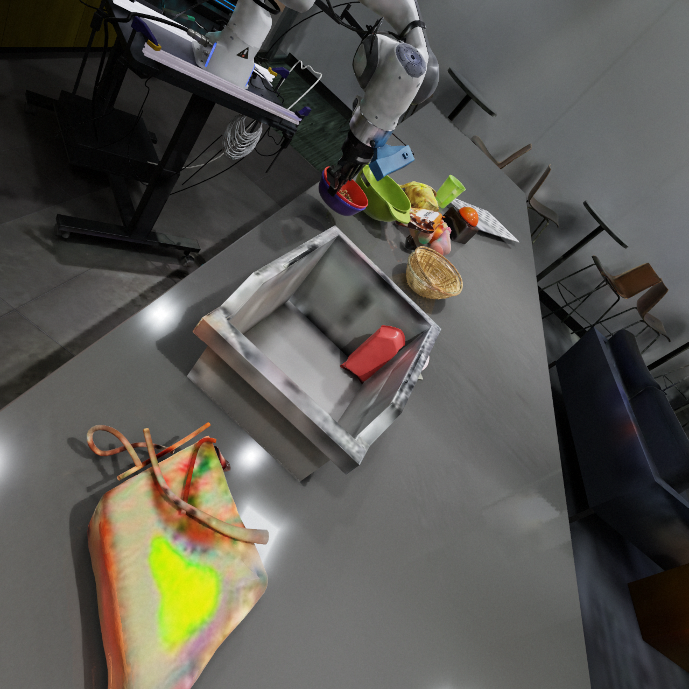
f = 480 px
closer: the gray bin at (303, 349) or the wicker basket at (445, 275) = gray bin
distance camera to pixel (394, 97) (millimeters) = 908
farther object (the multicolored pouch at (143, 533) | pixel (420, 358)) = pixel (420, 358)
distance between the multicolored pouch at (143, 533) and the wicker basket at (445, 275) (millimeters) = 1166
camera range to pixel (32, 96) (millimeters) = 2071
